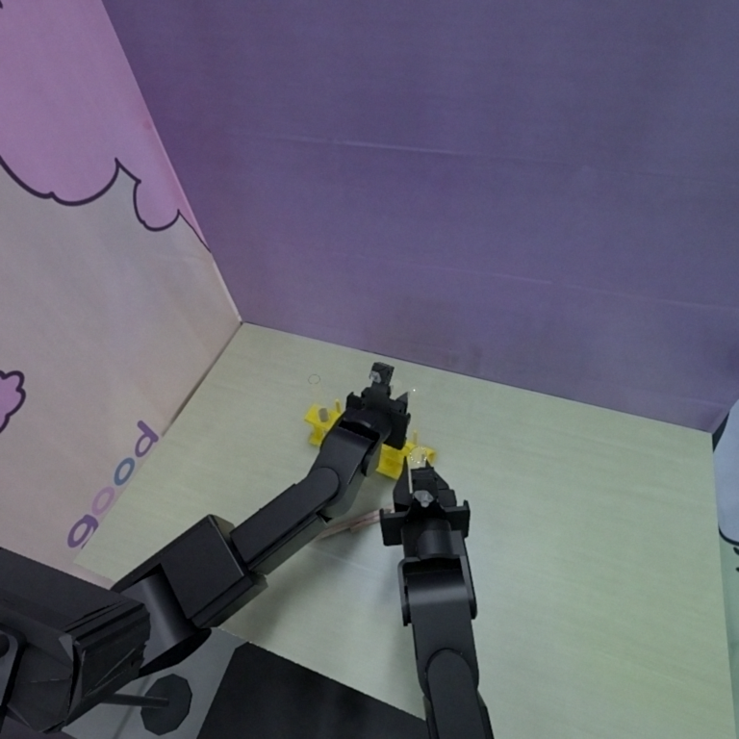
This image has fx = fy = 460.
Query: How much distance separates the camera from the wooden test tube holder at 373,520?
A) 45.9 inches
B) 31.8 inches
C) 22.1 inches
Result: B
Query: Could you check which is nearer to the camera, the surface at 63,604 or the surface at 556,690?
A) the surface at 63,604
B) the surface at 556,690
Result: A
Query: Is it the surface at 647,718 or the surface at 450,617 that's farther from the camera?
A) the surface at 450,617
B) the surface at 647,718
Result: B
Query: Estimate the camera's range to the surface at 654,712.
A) 24.8 inches
B) 53.5 inches
Result: A
Query: Along the viewing direction, how far away is the surface at 598,634?
A) 123.9 inches
B) 27.2 inches
C) 74.7 inches
D) 45.0 inches
Result: B
Query: How far is the surface at 338,702 from me, looking through this camera?
A) 91.0 inches
B) 41.4 inches
C) 18.8 inches
Result: B
